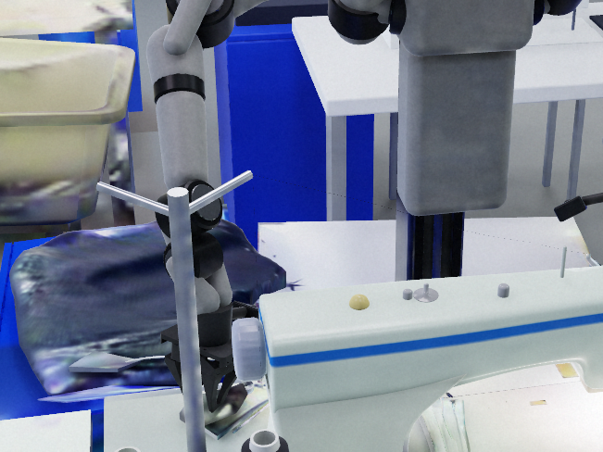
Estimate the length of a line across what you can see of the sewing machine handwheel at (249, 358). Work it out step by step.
Real size ≈ 7.2 cm
Edges: (246, 317), (251, 381)
Size in pixels = √((251 − 246)² + (381 − 317)²) = 64 px
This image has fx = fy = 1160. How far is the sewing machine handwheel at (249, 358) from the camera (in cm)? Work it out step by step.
Depth = focal length × real size ÷ size in pixels = 1160 × 7.2 ÷ 64 = 130.5 cm
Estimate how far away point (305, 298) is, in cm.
133.9
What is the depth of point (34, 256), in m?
1.829
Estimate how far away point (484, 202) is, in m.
1.848
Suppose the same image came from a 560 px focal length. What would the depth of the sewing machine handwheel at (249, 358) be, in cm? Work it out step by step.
Depth = focal length × real size ÷ size in pixels = 560 × 7.2 ÷ 64 = 63.0 cm
